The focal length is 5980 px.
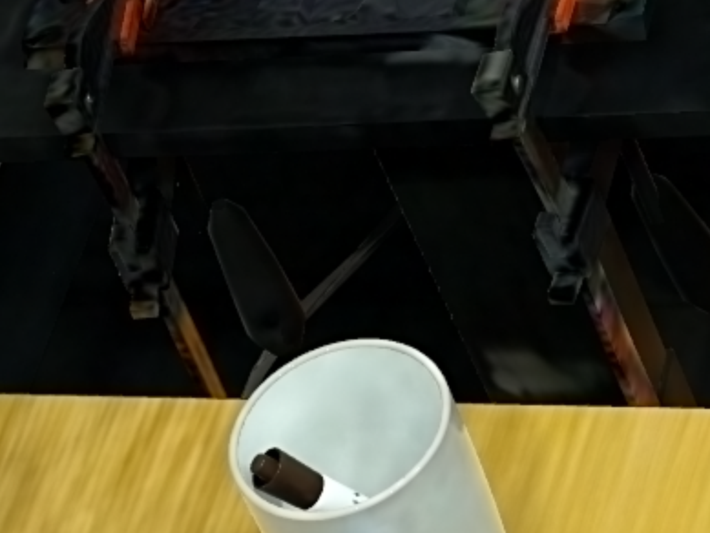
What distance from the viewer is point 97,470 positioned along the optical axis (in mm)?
2511

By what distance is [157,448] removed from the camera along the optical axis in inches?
98.78

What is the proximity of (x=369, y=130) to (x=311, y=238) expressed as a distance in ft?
3.498

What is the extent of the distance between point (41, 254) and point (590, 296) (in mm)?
1103

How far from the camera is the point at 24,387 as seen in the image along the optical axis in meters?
3.705

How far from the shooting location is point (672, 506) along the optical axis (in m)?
2.399

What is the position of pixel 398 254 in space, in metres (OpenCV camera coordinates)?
(0.027, -0.007, 3.684)

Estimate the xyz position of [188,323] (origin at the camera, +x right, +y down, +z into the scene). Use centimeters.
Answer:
(-7.7, 2.7, 277.8)

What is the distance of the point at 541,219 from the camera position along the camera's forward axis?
2628mm

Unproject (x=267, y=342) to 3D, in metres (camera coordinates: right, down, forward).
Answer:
(-0.042, 0.036, 2.861)

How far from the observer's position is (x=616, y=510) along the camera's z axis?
2.407 meters

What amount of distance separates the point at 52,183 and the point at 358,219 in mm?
196

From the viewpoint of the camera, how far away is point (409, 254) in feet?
12.076

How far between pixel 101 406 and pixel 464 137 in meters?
0.221

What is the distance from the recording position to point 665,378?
2.909 m

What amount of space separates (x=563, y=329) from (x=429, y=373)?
533mm

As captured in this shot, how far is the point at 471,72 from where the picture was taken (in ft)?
8.699
